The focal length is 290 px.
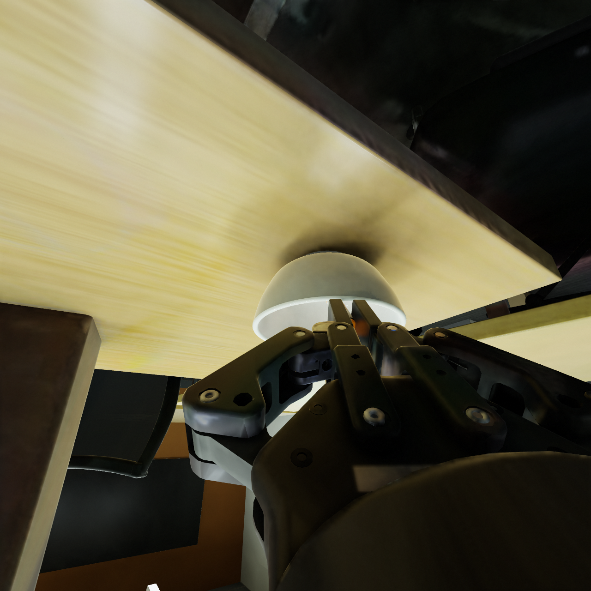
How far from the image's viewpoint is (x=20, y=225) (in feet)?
0.726

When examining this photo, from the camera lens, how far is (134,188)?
189 millimetres

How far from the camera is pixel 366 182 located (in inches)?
7.30

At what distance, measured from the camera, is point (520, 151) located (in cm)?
42.9

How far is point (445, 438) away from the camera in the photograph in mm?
72

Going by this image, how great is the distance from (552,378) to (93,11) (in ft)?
0.688

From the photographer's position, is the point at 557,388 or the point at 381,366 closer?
the point at 557,388

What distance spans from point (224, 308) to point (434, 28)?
2.785 ft

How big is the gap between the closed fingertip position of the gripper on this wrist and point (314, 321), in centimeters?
14.1

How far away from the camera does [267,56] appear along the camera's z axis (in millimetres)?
139

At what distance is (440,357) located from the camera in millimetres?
96

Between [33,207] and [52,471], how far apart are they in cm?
31.1

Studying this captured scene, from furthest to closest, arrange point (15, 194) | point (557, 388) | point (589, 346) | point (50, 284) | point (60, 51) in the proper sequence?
1. point (589, 346)
2. point (50, 284)
3. point (15, 194)
4. point (60, 51)
5. point (557, 388)

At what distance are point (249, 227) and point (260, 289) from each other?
0.342ft

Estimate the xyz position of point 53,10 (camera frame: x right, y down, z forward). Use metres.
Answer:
(-0.092, -0.108, 0.110)

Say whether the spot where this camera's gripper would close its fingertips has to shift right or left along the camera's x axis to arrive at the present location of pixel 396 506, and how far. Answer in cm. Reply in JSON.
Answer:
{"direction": "left", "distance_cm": 1.7}

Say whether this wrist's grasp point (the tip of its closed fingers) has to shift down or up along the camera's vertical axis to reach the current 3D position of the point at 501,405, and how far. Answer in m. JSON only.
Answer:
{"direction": "down", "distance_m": 0.030}

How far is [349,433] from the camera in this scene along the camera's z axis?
7.3 cm

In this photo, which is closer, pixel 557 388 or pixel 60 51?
pixel 557 388

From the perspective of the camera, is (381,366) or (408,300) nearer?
(381,366)

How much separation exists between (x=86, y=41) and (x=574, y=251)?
35.37 inches

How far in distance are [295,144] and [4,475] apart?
41.7 centimetres

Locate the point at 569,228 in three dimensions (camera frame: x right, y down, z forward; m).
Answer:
(0.573, -0.140, 0.609)

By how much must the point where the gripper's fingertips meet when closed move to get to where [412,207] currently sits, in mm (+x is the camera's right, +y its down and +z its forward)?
(53, -74, 34)

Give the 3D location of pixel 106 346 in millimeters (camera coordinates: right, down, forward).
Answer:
(-332, 89, 511)

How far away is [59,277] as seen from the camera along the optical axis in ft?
0.961

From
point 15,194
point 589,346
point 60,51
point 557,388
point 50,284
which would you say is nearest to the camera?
point 557,388
